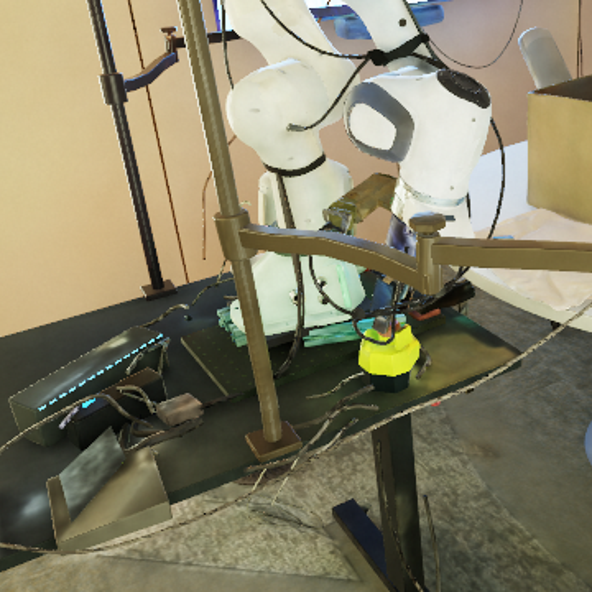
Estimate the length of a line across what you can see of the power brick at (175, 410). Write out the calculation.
True size ~ 5.9 cm
Edge pixels: (158, 417), (198, 402)
Apparent size = sqrt((198 - 158)**2 + (417 - 402)**2) = 43 px
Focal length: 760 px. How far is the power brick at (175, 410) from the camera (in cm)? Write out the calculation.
Distance from the camera = focal length * true size / apparent size = 760 * 5.9 / 43 = 104.3 cm
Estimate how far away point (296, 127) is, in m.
1.046
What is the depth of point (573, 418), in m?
2.205
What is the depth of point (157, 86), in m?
2.516
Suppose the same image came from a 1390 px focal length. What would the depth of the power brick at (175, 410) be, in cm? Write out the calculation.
Distance from the camera = focal length * true size / apparent size = 1390 * 5.9 / 43 = 190.7 cm
